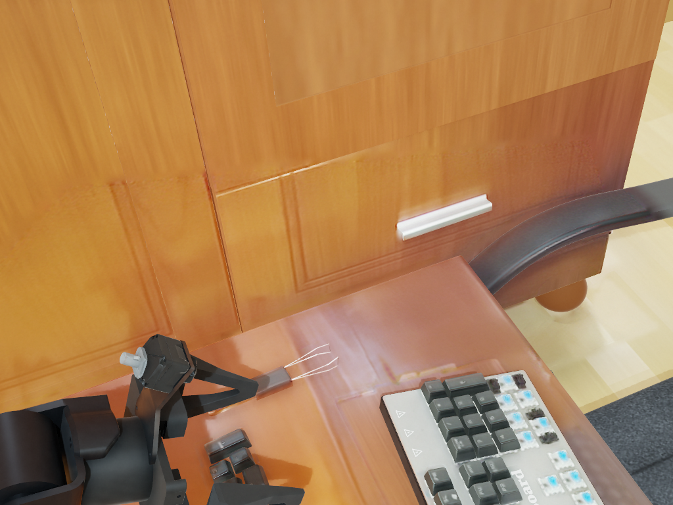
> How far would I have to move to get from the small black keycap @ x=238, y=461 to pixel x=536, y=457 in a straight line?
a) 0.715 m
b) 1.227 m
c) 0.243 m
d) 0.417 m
c
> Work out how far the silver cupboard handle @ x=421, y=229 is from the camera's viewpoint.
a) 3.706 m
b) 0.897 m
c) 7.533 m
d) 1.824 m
b
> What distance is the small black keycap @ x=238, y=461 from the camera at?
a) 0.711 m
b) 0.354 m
a
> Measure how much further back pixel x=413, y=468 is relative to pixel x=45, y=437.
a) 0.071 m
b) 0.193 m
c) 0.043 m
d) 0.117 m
d
